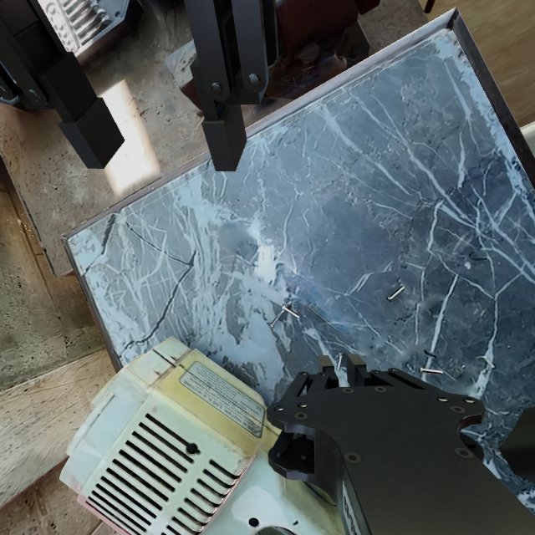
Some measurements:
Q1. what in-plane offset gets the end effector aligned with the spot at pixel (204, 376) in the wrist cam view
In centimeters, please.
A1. 8.8 left / 1.5 down

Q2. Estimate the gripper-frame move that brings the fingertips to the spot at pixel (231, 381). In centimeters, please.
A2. 7.1 left / 2.6 down / 3.6 forward

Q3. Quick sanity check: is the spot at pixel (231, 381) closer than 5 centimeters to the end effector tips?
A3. no

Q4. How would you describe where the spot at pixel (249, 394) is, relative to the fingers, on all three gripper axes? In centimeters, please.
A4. 5.7 left / 3.5 down / 3.3 forward

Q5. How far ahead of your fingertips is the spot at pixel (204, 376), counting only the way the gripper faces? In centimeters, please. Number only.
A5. 2.0

